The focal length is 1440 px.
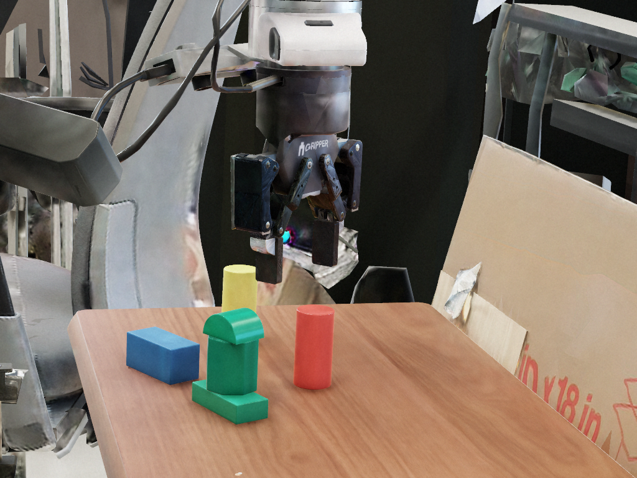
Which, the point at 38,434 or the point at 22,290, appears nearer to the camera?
the point at 38,434

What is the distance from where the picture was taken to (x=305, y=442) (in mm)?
1006

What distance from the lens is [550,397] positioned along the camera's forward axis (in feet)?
3.78

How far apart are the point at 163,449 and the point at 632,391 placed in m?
0.34

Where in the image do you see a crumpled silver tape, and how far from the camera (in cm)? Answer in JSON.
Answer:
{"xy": [458, 296], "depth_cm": 134.5}

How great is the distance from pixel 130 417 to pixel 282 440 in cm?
11.5

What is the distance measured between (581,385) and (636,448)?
0.339 feet

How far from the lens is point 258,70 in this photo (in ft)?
3.67

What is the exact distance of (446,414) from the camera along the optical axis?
3.532ft

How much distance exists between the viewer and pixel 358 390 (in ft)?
3.68

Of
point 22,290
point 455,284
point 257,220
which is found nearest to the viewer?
point 257,220

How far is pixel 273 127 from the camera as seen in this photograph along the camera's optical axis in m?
1.11

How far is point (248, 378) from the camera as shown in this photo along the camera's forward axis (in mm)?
1050

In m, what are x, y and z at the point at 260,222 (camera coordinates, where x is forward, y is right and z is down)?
(1.092, -0.044, -0.013)

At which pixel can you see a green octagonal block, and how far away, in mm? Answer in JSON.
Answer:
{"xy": [227, 363], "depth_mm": 1042}

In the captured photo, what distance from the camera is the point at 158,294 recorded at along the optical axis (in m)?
1.82

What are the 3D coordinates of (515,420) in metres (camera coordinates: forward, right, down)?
(1.070, 0.146, 0.135)

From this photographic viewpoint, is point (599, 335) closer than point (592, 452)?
No

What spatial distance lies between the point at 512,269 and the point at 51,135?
2.225ft
